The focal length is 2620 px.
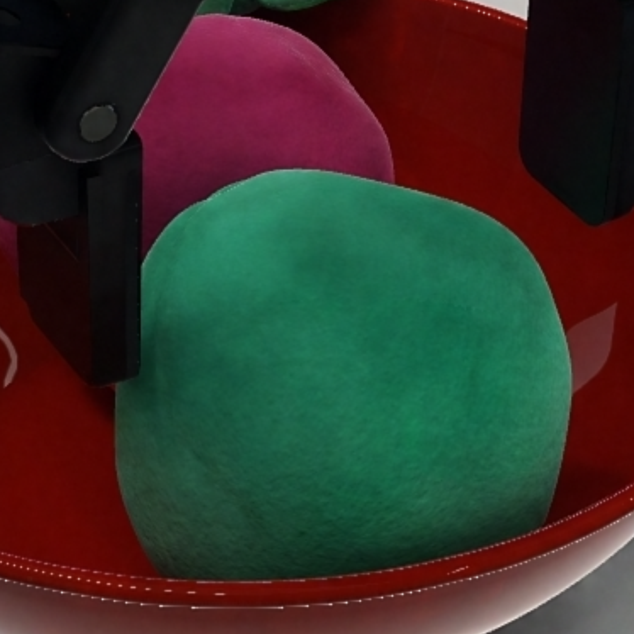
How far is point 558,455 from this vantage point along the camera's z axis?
1.160 feet

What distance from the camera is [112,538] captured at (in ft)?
1.309

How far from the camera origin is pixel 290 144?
394mm

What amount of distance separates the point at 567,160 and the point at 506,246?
0.069 ft

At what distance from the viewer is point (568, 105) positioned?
0.363m

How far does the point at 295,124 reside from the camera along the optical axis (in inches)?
15.61

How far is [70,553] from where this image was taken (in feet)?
1.297

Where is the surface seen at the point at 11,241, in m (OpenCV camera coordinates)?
(-0.047, -0.012, 0.406)

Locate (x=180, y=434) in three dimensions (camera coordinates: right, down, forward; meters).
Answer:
(-0.018, 0.015, 0.341)

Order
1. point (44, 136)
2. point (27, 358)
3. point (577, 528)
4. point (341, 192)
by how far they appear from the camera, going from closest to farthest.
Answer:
point (44, 136)
point (577, 528)
point (341, 192)
point (27, 358)

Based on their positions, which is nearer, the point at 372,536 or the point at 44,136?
the point at 44,136

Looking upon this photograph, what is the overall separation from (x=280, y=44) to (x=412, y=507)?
100 millimetres

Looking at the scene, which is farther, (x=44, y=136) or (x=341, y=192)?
(x=341, y=192)

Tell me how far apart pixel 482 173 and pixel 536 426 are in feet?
0.324

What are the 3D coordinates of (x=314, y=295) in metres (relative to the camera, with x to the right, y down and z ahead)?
(0.000, -0.003, 0.337)

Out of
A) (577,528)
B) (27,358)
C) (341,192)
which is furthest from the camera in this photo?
(27,358)

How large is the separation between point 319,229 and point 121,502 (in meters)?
0.080

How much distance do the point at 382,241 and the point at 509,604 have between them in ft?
0.164

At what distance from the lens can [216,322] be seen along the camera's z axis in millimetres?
340

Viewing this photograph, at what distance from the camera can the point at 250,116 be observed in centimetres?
39.3

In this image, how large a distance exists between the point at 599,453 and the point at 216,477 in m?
0.080

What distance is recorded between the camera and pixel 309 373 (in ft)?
1.095

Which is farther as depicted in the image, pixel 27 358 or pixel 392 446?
pixel 27 358
